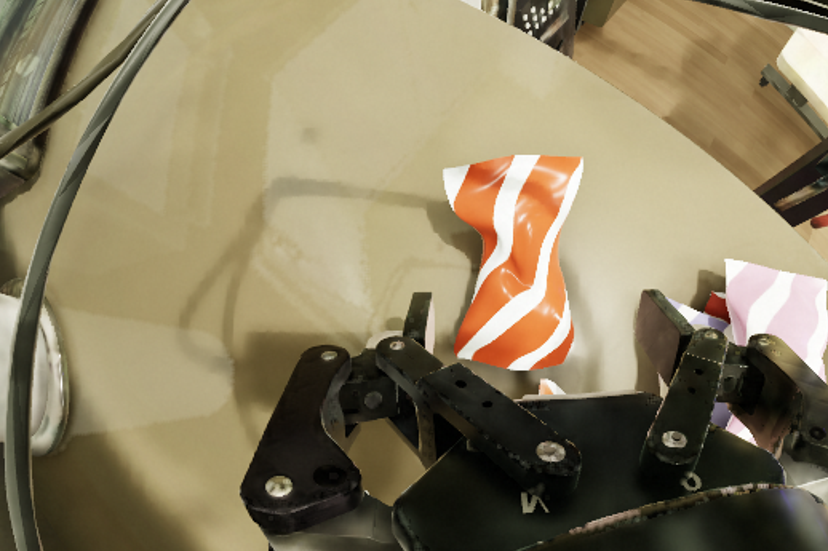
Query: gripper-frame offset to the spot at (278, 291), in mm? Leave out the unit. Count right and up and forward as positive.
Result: (-146, -28, 71)
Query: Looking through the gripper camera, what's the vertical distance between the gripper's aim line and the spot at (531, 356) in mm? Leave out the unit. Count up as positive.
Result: -51
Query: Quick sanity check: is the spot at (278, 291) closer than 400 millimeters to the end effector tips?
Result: Yes
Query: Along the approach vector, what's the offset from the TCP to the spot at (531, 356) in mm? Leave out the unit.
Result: 40
